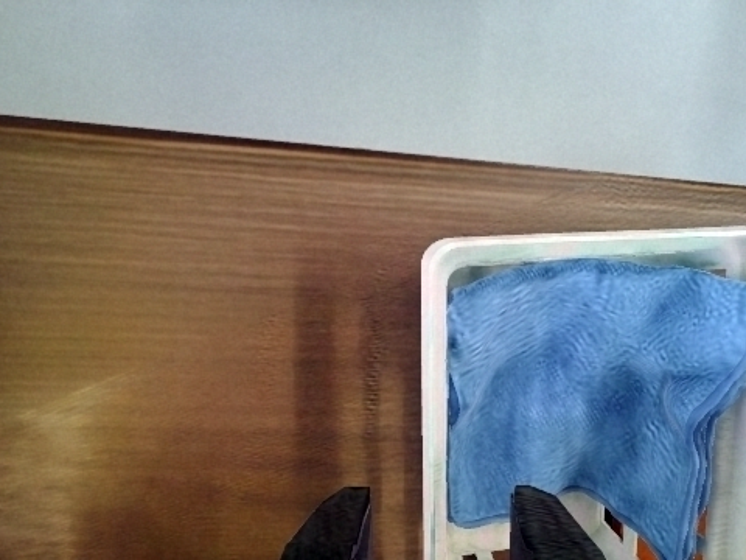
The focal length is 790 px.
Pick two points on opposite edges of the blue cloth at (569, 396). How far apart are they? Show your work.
Physical span ~ 8.0 cm
Endpoints: (447, 377), (716, 420)
Span in pixels = sqrt((716 - 447)**2 + (420 - 377)**2) = 272 px
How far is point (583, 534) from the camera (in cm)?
16.9
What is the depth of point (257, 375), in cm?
25.9
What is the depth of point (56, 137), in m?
0.231
